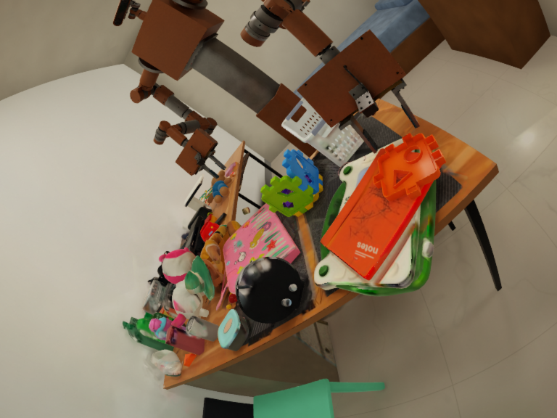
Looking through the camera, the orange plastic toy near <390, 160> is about 15 inches away.
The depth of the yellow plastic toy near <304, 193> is 22 inches.
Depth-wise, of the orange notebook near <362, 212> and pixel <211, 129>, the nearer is the orange notebook near <362, 212>.
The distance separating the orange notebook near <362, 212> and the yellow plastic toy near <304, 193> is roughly 8 inches.
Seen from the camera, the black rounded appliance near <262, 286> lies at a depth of 17 inches.
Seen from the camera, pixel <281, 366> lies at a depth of 33 inches.
